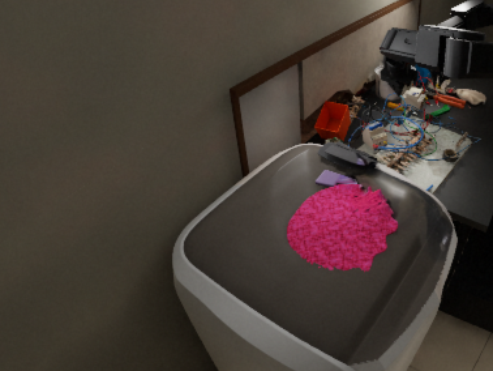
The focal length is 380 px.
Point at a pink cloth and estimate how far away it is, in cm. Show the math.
Location: (354, 225)
Edge pixels: (288, 225), (396, 229)
Apparent size = √((396 - 288)² + (229 - 225)²) = 108 px
True size ≈ 23.7 cm
Depth = focal length × true size / apparent size = 380 × 23.7 / 108 = 83.4 cm
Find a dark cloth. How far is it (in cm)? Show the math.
Location: (331, 149)
Edge pixels: (322, 146), (374, 168)
Apparent size = √((374 - 322)² + (168 - 146)²) = 56 px
True size ≈ 15.9 cm
Depth = focal length × true size / apparent size = 380 × 15.9 / 56 = 107.9 cm
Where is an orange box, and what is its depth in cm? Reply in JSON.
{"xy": [338, 112], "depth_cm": 135.3}
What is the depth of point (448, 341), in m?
1.454
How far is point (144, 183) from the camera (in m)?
0.820
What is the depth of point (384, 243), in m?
0.769
